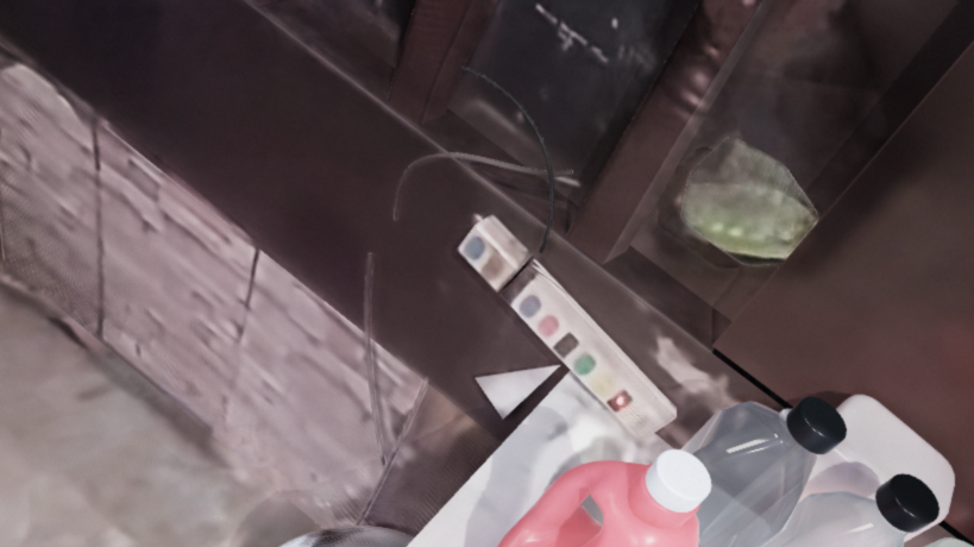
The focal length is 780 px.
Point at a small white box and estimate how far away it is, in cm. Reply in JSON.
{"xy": [495, 238], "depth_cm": 80.7}
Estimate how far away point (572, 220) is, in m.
0.825
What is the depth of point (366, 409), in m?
1.141
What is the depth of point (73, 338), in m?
1.455
